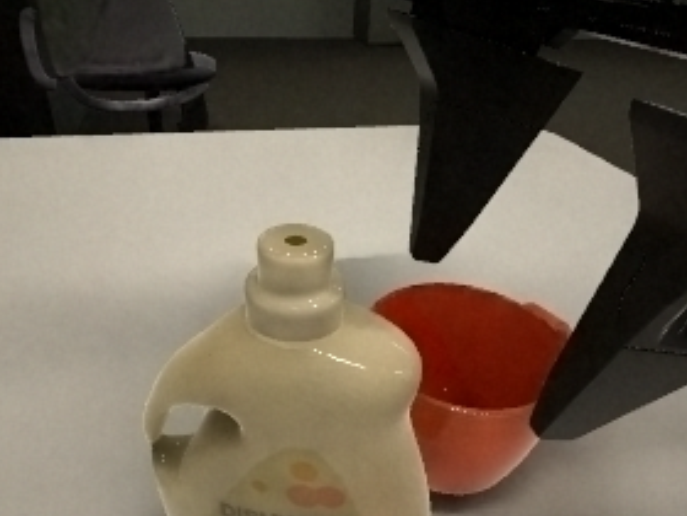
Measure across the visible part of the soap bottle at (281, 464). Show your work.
Physical span: about 5.9 cm
Edge pixels: (154, 467), (421, 461)
Apparent span = sqrt((421 - 154)^2 + (467 - 461)^2) = 267 px
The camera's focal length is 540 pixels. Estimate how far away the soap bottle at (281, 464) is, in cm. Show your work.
Distance from the camera = focal length * physical span / apparent span = 540 * 5.9 / 267 = 11.9 cm
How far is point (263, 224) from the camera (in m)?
0.30
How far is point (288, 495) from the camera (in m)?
0.10
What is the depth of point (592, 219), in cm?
32.2
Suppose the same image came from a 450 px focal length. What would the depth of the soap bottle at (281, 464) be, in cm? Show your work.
Distance from the camera = focal length * physical span / apparent span = 450 * 5.9 / 267 = 9.9 cm
